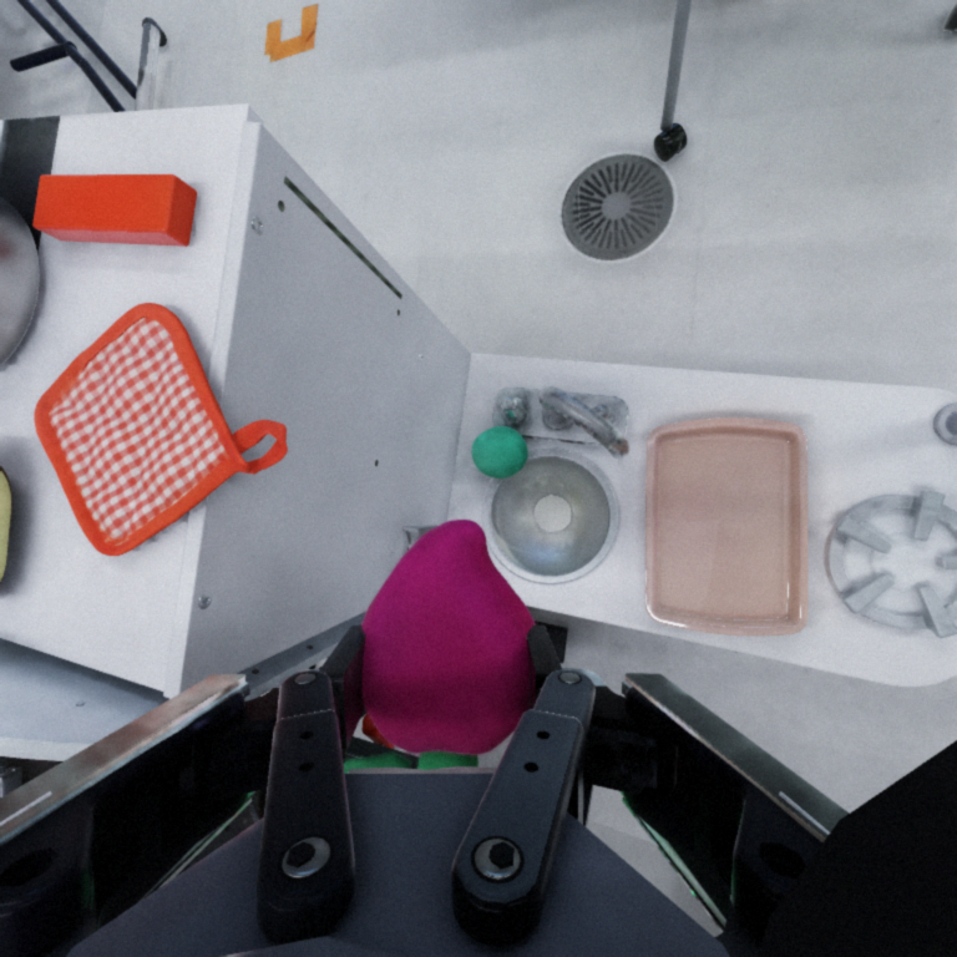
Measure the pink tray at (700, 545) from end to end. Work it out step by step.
Real size ≈ 22.2 cm
Edge pixels: (727, 417), (727, 635)
Apparent size = 635 - 417 = 218 px
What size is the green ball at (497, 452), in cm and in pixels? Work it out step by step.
Real size ≈ 6.5 cm
Edge pixels: (473, 461), (527, 443)
Apparent size = √((527 - 473)² + (461 - 443)²) = 57 px
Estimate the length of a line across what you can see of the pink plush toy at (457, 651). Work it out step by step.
Real size ≈ 5.0 cm
Edge pixels: (365, 641), (528, 659)
Apparent size = √((528 - 365)² + (659 - 641)²) = 164 px
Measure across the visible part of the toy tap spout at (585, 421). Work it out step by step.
Real size ≈ 9.6 cm
Edge pixels: (539, 394), (630, 448)
Apparent size = √((630 - 539)² + (448 - 394)²) = 106 px
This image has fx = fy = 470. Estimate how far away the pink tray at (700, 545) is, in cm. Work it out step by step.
Distance = focal length × real size / apparent size = 470 × 22.2 / 218 = 47.9 cm
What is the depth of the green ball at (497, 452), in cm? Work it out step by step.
Distance = focal length × real size / apparent size = 470 × 6.5 / 57 = 53.6 cm
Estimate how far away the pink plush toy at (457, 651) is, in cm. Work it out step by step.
Distance = focal length × real size / apparent size = 470 × 5.0 / 164 = 14.3 cm
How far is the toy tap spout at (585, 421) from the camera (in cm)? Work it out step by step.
Distance = focal length × real size / apparent size = 470 × 9.6 / 106 = 42.6 cm
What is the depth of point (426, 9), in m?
1.12
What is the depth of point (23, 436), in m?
0.27
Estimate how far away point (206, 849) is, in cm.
35.9
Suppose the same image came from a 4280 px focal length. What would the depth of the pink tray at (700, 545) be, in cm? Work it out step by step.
Distance = focal length × real size / apparent size = 4280 × 22.2 / 218 = 435.9 cm
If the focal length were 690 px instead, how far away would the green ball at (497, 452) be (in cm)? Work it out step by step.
Distance = focal length × real size / apparent size = 690 × 6.5 / 57 = 78.7 cm
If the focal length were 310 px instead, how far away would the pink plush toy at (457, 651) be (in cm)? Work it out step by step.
Distance = focal length × real size / apparent size = 310 × 5.0 / 164 = 9.5 cm
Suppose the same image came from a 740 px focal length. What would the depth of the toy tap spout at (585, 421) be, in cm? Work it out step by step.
Distance = focal length × real size / apparent size = 740 × 9.6 / 106 = 67.0 cm
